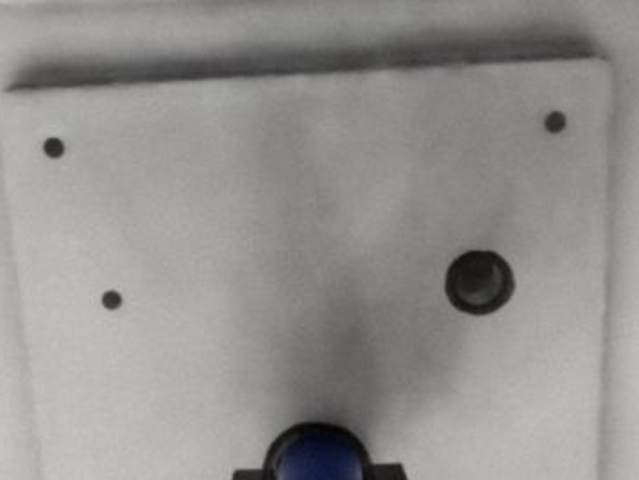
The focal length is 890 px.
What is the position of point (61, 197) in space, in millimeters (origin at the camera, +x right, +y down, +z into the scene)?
(-48, -8, 162)

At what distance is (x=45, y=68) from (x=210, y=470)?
0.274 ft

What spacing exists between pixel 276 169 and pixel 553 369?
0.07 meters

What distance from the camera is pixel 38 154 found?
16.0 centimetres

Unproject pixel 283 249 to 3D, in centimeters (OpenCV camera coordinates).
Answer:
(-0.7, 0.2, 16.5)

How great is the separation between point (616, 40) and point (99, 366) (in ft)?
0.38

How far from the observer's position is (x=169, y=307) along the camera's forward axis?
0.546ft

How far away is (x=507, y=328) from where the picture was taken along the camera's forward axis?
16.9cm

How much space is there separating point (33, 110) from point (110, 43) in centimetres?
1.9

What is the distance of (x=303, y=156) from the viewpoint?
16.1 cm

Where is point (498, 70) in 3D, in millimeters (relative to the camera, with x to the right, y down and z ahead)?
(31, -30, 159)

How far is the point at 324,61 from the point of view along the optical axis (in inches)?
6.54

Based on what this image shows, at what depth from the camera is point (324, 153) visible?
16.1 centimetres

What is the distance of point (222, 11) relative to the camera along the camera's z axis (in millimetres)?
164

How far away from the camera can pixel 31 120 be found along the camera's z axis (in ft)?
0.52

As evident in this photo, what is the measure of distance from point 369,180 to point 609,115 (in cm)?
4.4

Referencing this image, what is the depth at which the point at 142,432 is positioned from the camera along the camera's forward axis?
0.17 meters

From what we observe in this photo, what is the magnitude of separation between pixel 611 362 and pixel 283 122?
8.1 cm
